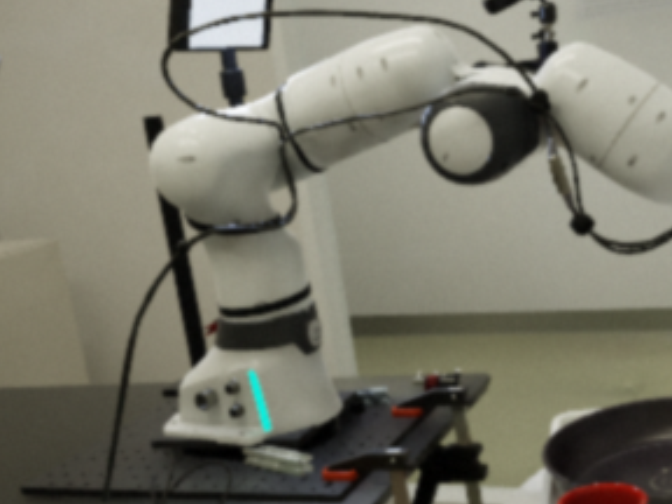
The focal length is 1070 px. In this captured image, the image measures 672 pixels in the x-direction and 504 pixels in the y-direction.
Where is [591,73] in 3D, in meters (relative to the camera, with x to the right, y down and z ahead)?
(0.253, -0.178, 1.038)

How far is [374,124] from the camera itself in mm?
1161

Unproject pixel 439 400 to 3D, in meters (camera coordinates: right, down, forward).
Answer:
(0.132, 0.188, 1.343)

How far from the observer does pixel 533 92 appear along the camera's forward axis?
3.417ft

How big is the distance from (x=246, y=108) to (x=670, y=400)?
0.66 meters

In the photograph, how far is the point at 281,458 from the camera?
123.6 centimetres

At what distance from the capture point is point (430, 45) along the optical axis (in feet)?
3.69

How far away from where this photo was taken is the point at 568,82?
1044 millimetres

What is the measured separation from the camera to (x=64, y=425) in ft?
5.36

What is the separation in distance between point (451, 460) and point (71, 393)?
736mm

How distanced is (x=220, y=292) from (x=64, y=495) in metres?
0.30

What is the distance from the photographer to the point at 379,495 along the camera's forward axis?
1159 millimetres

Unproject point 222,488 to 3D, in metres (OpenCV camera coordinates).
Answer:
(-0.126, 0.268, 1.232)

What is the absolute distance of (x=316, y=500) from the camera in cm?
116.9

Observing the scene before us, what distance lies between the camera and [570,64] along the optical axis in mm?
1047
